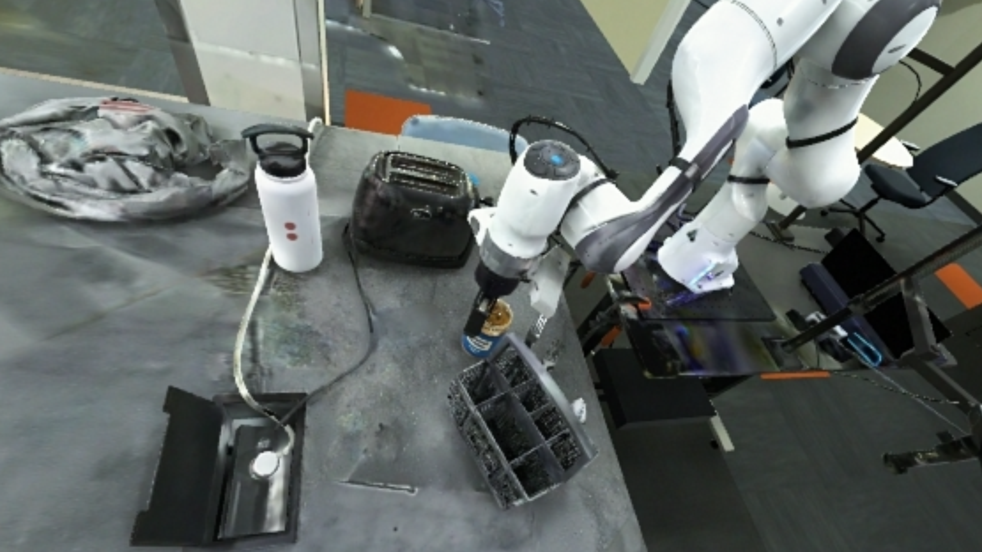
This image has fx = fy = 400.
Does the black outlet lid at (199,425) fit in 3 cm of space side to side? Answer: no
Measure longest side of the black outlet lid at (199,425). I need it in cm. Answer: The longest side of the black outlet lid at (199,425) is approximately 20 cm.
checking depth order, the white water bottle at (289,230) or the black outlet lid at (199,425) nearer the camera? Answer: Comparing how far the white water bottle at (289,230) and the black outlet lid at (199,425) are from the camera, the nearer is the black outlet lid.
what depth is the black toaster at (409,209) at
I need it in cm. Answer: In camera coordinates, the black toaster at (409,209) has a depth of 76 cm.
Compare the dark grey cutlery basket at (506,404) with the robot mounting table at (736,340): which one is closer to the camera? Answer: Comparing the dark grey cutlery basket at (506,404) with the robot mounting table at (736,340), the nearer to the camera is the dark grey cutlery basket.
